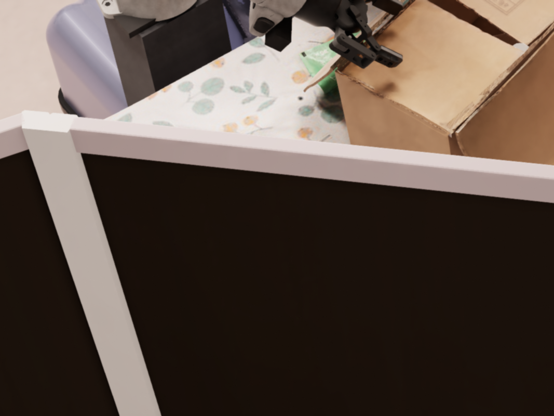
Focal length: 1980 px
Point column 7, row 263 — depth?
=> Roughly 1.68 m.
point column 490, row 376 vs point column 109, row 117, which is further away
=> Point column 109, row 117.
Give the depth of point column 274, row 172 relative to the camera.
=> Roughly 1.54 m.
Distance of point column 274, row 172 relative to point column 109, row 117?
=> Roughly 1.34 m.
